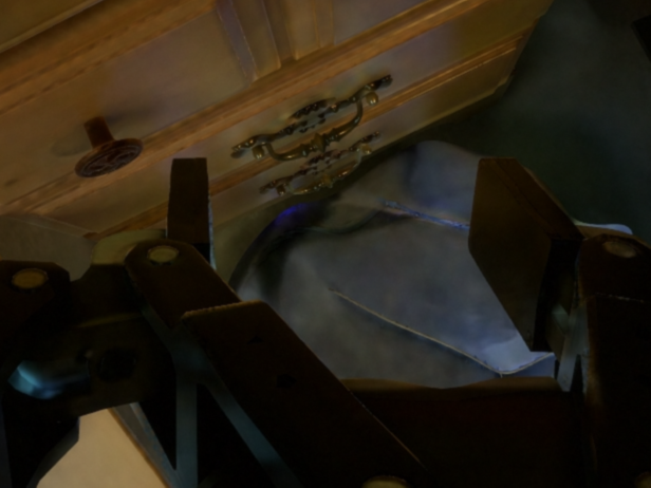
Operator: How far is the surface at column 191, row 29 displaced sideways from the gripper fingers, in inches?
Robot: 1 in left.
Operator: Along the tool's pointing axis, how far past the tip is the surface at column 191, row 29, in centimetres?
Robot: Roughly 16 cm.
